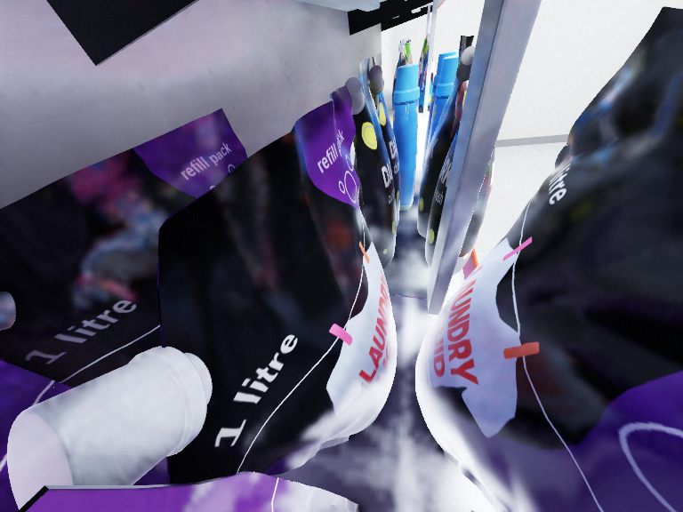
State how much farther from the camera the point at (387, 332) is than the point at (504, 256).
Approximately 2.6cm
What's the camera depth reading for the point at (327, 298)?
Approximately 8.3cm
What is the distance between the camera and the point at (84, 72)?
Approximately 15.7cm
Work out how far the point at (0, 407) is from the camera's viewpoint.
Approximately 6.1cm
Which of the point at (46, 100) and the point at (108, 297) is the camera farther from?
The point at (46, 100)
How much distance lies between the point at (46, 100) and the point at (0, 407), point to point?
Approximately 19.8cm
